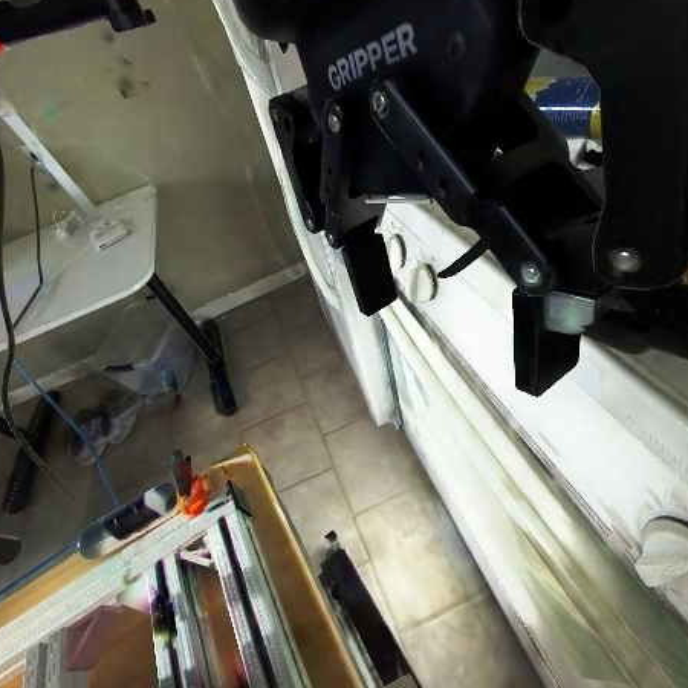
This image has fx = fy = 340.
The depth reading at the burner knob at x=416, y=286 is 45.3 centimeters.
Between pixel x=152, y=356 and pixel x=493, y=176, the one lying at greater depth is pixel x=152, y=356.
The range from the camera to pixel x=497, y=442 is 43.8 centimeters.
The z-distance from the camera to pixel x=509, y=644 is 82.4 centimeters.
